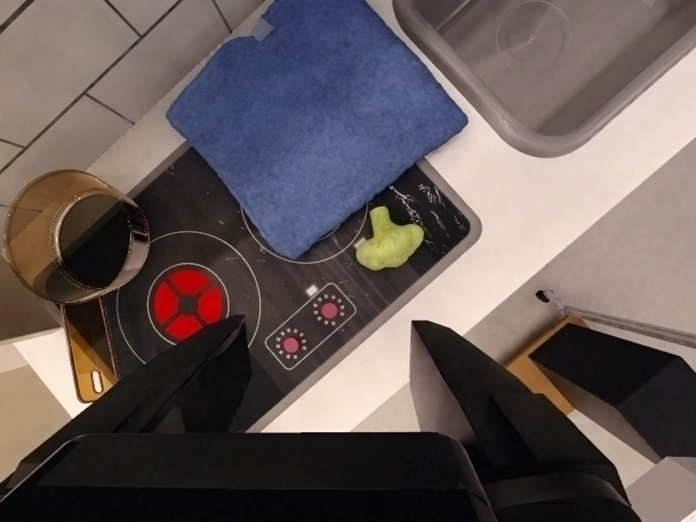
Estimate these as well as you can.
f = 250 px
* **the clear brown toy pan at 62,220 depth value (inches):** 7.1
* **the green vegetable at 384,251 → the blue folded towel at 299,94 length (inches):** 4.6
* **measured depth of the green vegetable at 384,251 (inches):** 5.8
* **the blue folded towel at 299,94 depth (inches):** 6.3
* **the spot at pixel 519,189 depth value (inches):** 6.8
* **the spot at pixel 461,128 camera range (inches):** 6.3
